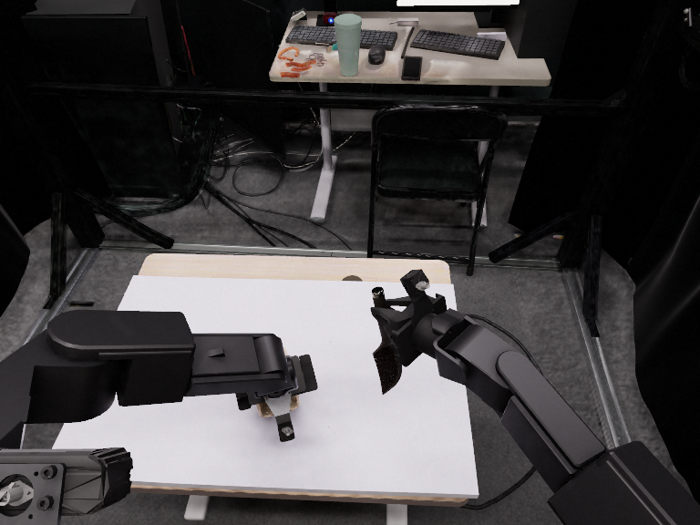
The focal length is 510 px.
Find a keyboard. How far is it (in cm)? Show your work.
Pixel: (424, 39)
Opposite edges: (411, 43), (504, 46)
Span in pixels = √((504 - 411)² + (46 - 43)²) = 93 px
Physical span ≈ 34.6 cm
Distance = focal length · physical span / span in pixels = 510 · 34.6 / 93 = 189.7 cm
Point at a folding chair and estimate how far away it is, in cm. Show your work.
Pixel: (446, 163)
Opposite edges: (371, 172), (486, 192)
Span in pixels = √((486 - 371)² + (192 - 172)²) = 117 px
Physical span ≈ 44.0 cm
Distance = focal length · physical span / span in pixels = 510 · 44.0 / 117 = 191.8 cm
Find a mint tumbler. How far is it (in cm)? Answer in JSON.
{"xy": [350, 50], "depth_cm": 169.1}
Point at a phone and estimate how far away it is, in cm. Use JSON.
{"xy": [413, 68], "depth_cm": 177.6}
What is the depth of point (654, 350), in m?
1.563
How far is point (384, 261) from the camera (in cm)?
131.8
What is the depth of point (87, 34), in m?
1.828
